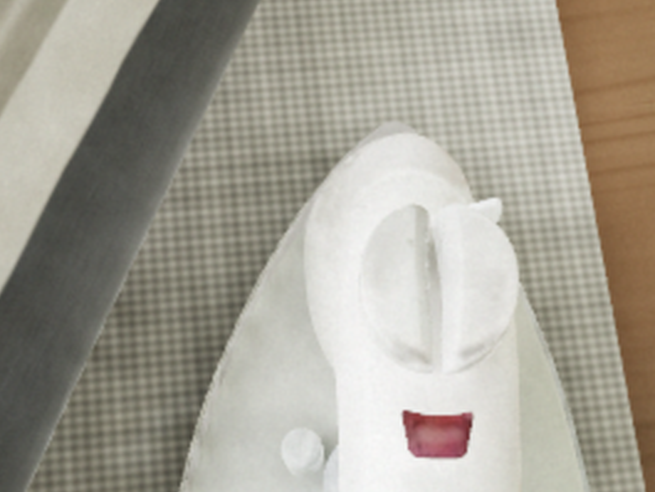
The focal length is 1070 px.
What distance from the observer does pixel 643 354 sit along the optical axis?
317mm

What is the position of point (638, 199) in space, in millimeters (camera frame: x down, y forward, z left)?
(-15, 337, -98)

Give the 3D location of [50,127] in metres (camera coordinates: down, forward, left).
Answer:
(-0.021, 0.203, 0.050)

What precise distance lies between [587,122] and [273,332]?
0.450 feet

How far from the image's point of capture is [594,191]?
33.7 centimetres

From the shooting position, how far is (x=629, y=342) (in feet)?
1.043

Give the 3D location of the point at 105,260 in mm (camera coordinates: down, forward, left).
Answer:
(3, 219, 45)

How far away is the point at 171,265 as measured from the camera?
0.321 m

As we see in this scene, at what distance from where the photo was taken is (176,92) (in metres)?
0.232

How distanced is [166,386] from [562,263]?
125 millimetres

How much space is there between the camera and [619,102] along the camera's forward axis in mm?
350

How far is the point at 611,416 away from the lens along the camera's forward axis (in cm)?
30.7

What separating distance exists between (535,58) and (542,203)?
0.051m

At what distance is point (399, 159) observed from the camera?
0.815ft

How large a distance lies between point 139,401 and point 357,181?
0.329 ft

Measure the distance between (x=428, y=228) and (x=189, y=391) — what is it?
0.436 feet

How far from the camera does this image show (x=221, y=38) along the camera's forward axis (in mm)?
247
